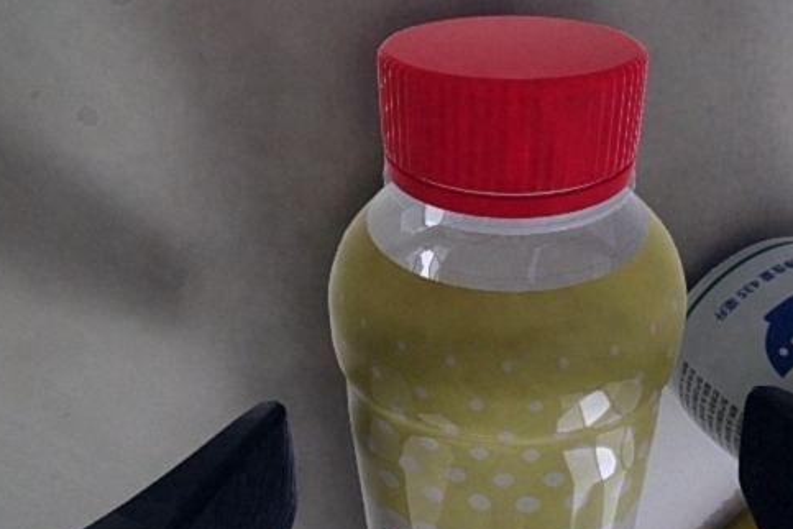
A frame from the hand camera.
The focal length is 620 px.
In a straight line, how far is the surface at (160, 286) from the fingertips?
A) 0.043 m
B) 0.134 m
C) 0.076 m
C
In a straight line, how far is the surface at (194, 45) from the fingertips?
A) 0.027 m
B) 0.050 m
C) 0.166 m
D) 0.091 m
D
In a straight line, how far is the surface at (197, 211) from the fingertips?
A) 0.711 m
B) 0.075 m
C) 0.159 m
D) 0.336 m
B
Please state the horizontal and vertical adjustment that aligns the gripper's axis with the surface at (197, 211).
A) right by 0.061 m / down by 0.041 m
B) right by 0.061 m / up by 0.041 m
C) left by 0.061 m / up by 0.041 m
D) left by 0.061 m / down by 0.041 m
C
